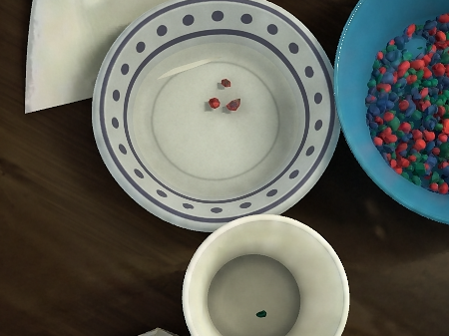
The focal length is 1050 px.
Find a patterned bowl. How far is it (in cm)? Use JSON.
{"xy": [258, 166], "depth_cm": 68.4}
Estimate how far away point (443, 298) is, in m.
0.687
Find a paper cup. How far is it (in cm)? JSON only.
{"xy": [275, 248], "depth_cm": 64.0}
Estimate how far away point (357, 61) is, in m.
0.668
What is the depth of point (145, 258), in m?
0.668
